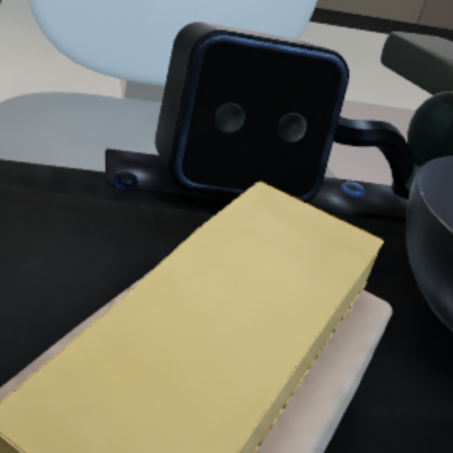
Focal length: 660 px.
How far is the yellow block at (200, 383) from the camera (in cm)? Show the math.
Actual size ≈ 2.7 cm
Endpoints: (124, 295), (257, 448)
Size in the image = √((257 − 124)² + (448 − 295)²) = 203 px
Depth = focal length × actual size ÷ size in the image = 660 × 2.7 ÷ 203 = 8.8 cm
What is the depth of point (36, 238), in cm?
16.1
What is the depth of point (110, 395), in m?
0.079
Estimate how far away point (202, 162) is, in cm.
18.1
